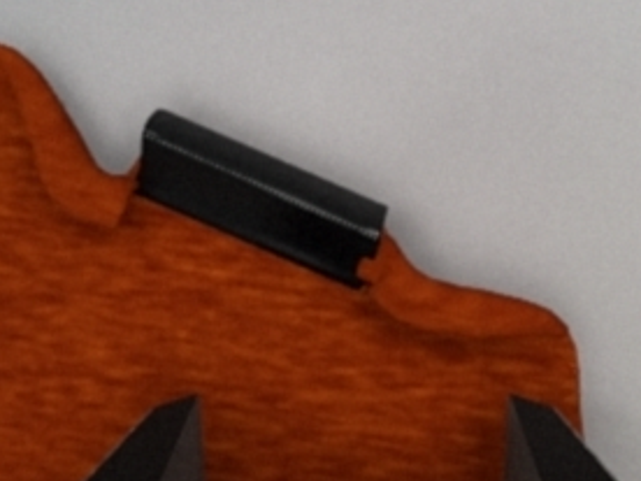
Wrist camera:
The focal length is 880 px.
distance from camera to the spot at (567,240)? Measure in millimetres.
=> about 172 mm
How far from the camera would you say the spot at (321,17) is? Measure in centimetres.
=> about 17.6 cm
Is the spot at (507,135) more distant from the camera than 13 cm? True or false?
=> true
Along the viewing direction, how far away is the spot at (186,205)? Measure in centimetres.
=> about 17.0 cm
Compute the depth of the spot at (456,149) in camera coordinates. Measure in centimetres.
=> about 17.3 cm
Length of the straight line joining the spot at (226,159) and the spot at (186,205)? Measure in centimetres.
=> about 1.3 cm
